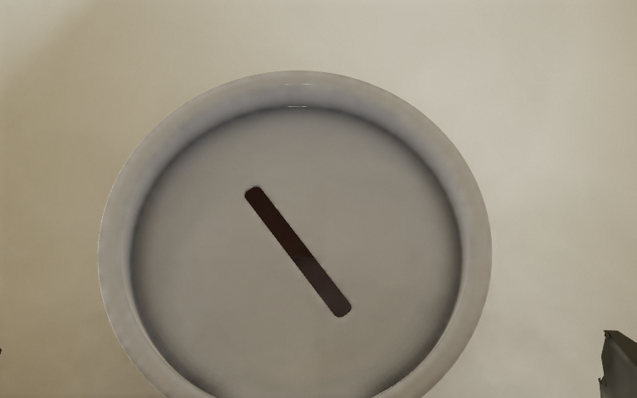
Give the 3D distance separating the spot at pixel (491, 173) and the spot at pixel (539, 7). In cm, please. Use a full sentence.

The spot at pixel (539, 7) lies at a distance from the spot at pixel (491, 173) of about 8 centimetres.

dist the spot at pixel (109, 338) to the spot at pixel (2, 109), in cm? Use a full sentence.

A string stretched from the spot at pixel (109, 338) to the spot at pixel (2, 109) would measure 10 centimetres.

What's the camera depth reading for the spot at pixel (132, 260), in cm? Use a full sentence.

The spot at pixel (132, 260) sits 14 centimetres from the camera.

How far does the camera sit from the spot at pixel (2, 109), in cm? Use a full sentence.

Seen from the camera, the spot at pixel (2, 109) lies at a depth of 28 centimetres.

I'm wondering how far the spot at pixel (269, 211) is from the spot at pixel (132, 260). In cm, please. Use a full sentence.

The straight-line distance between the spot at pixel (132, 260) and the spot at pixel (269, 211) is 7 centimetres.

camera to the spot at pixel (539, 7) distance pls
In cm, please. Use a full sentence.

In this image, the depth of the spot at pixel (539, 7) is roughly 30 centimetres.

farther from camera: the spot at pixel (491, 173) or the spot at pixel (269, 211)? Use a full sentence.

Out of the spot at pixel (491, 173) and the spot at pixel (269, 211), the one further from the camera is the spot at pixel (491, 173).

